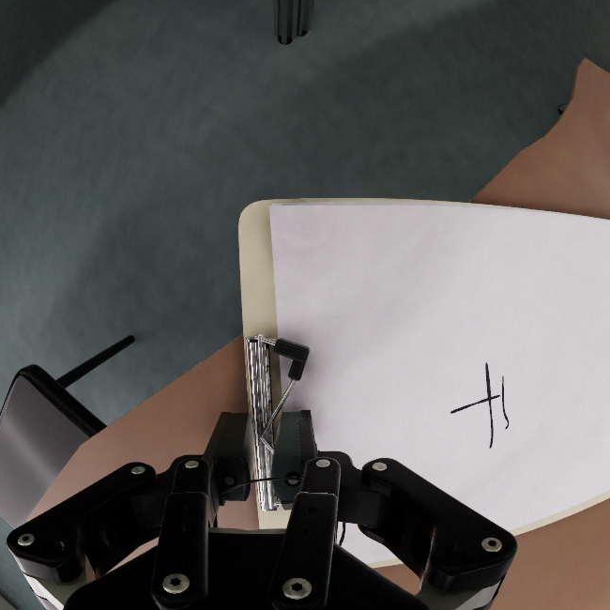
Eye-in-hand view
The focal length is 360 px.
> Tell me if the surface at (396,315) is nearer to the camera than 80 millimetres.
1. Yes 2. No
2
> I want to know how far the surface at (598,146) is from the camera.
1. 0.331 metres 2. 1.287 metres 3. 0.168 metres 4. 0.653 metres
3
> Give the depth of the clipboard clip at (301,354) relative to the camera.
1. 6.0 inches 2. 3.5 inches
1
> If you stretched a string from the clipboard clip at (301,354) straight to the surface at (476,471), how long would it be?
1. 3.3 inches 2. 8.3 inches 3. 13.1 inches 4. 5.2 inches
4
